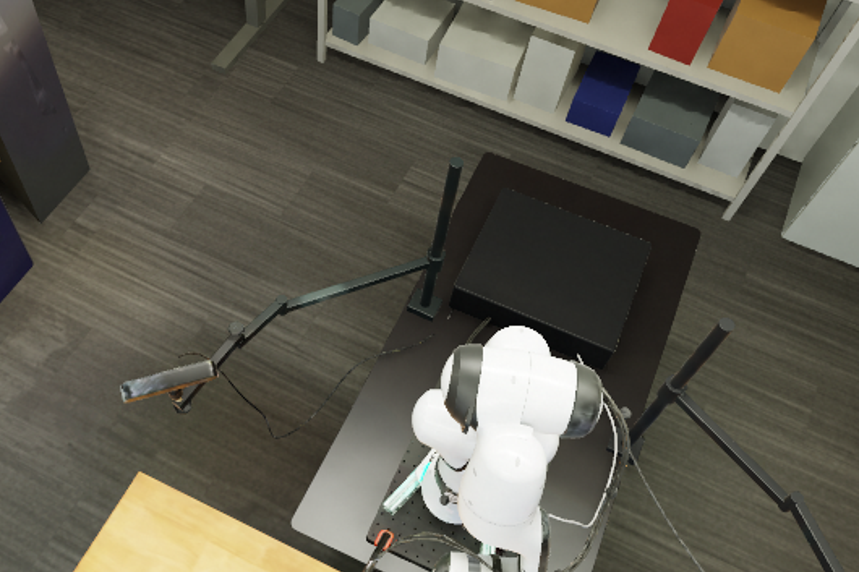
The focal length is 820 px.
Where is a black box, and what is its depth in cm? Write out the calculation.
Position in the image: (508, 274)
Edges: (473, 245), (630, 307)
Span in pixels = sqrt((630 - 473)**2 + (307 - 245)**2) = 169 px
Actual span ~ 40.0 cm
Depth = focal length * actual span / span in pixels = 820 * 40.0 / 169 = 194.1 cm
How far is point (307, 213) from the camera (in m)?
3.16
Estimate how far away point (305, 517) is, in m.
1.75
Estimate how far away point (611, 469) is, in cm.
181.1
